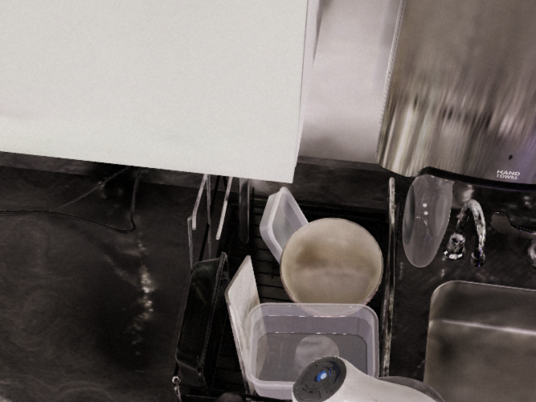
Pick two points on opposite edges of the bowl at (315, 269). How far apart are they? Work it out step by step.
Physical span ≈ 14.7 cm
Edge pixels: (280, 259), (383, 262)
Apparent span = sqrt((383 - 280)^2 + (262 - 259)^2) = 103 px
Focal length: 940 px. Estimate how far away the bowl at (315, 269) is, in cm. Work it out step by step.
Distance from the camera = focal length * physical span / apparent span = 940 * 14.7 / 103 = 134.2 cm
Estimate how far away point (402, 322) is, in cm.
151.9
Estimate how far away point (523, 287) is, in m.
1.523
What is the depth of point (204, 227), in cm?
164.3
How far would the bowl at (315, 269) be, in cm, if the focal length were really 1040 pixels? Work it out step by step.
Distance from the camera = focal length * physical span / apparent span = 1040 * 14.7 / 103 = 148.4 cm
